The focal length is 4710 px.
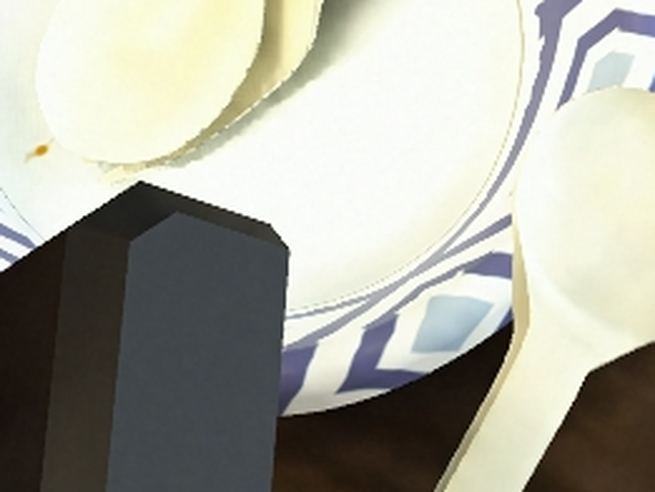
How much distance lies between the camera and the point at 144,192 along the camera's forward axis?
1.840ft

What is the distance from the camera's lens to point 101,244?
553 millimetres

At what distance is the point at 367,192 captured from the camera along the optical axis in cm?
83.7

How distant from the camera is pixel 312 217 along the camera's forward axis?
83.5 cm

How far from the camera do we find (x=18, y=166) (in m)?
0.838

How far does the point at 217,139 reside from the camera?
0.841 meters

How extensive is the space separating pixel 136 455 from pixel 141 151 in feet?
0.961

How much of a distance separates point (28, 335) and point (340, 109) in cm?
29.1

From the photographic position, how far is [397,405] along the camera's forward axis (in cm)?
82.5

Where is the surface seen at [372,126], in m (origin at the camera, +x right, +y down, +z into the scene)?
(0.008, -0.021, 0.841)

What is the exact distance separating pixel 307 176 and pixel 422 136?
0.072 ft

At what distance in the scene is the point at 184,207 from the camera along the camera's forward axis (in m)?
0.561

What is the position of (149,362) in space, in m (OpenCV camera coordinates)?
(-0.021, 0.014, 0.548)

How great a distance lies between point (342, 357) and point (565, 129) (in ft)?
0.236
